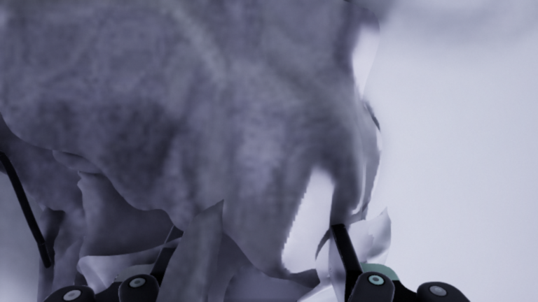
Operator: I need to center on the black cable @ <5, 161>. Shift left or right?
Robot: Left
Operator: Work out how far left or right point <242, 274> is from the claw.
Robot: 1.4 centimeters left
Operator: Identify whether the end effector should move up or down in the wrist image to point at the black cable @ <5, 161>.
Robot: Up
Operator: How do I get my jaws over to point <424, 181>? Need all three directions.
Robot: 10.4 centimeters right, 0.4 centimeters up, 6.1 centimeters forward
Operator: Find the depth of the black cable @ <5, 161>.
Robot: 16.9 centimeters
Operator: how much do we shift the wrist sideways to center the fingers on point <527, 198>
Robot: 17.2 centimeters right
Operator: Along the direction of approach, how far does point <527, 198> lie ahead of the tips?
Robot: 6.1 centimeters
